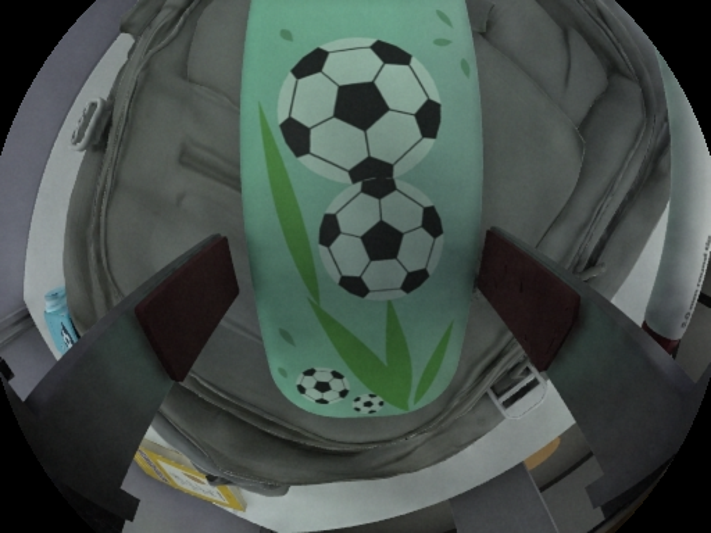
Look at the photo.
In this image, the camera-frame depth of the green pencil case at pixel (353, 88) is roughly 6.1 cm.
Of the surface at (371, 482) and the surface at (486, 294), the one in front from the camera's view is the surface at (486, 294).
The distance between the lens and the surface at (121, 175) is 9.1 cm.
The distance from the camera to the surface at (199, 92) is 9.2 cm.
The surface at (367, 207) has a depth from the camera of 7.2 cm.
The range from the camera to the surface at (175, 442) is 11.8 cm.
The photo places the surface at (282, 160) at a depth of 6.7 cm.
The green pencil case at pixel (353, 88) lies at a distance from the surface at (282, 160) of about 3.0 cm.
